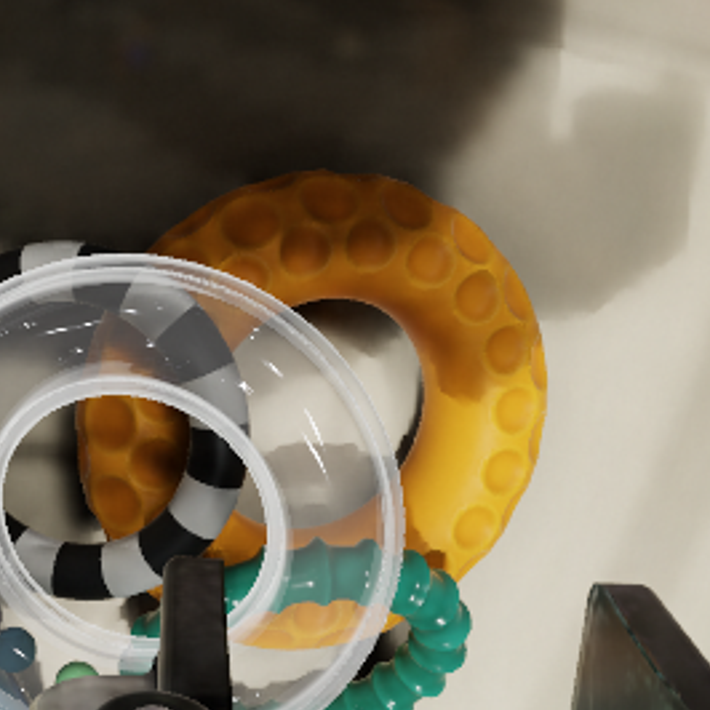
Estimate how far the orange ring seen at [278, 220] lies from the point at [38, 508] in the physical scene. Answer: 6.9 centimetres
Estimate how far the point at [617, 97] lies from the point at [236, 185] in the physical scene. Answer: 7.6 centimetres
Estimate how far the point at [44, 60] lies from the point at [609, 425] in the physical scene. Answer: 13.5 centimetres
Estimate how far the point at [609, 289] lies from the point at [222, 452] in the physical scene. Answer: 9.9 centimetres
